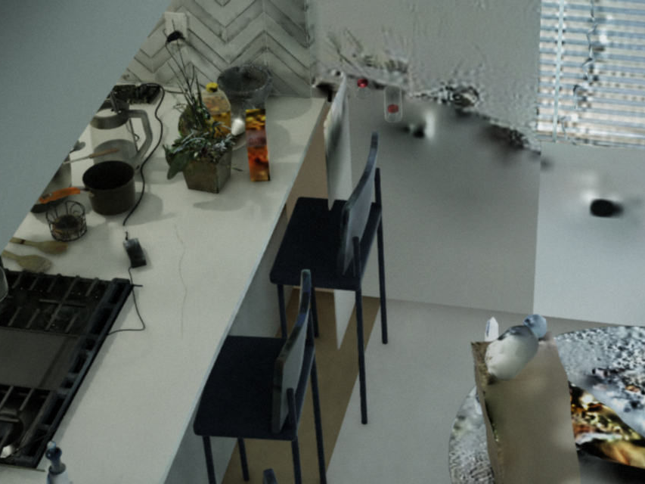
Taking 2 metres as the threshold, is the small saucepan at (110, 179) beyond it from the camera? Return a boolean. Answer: true
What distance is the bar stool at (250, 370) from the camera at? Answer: 4.24 metres
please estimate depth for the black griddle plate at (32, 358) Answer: 3.93 metres
